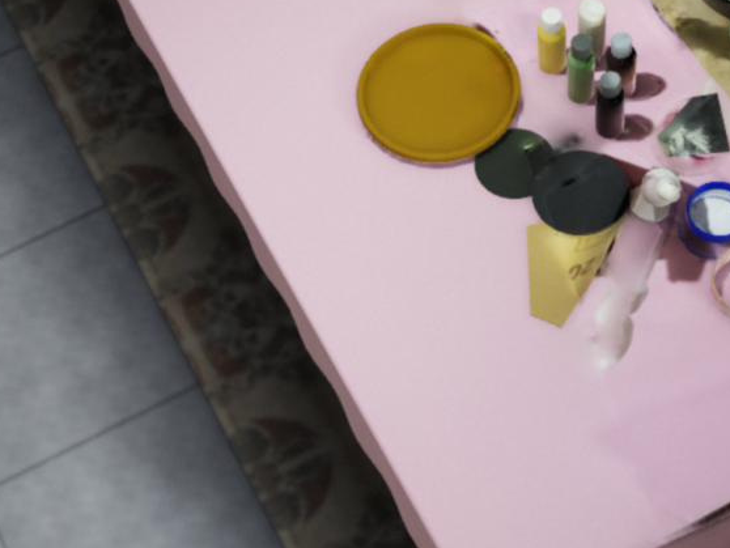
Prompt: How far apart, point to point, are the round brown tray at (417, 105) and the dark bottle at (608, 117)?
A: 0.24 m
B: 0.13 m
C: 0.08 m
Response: A

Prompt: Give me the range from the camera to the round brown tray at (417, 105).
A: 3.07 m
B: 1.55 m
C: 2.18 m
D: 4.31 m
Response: C

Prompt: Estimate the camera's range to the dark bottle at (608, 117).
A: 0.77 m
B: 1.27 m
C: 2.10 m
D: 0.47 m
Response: C

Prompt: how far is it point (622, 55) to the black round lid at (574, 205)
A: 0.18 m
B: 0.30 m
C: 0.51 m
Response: A

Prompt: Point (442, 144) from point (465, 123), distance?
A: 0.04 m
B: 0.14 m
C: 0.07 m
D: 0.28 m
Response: A

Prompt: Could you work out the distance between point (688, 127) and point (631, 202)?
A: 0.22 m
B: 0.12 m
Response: B

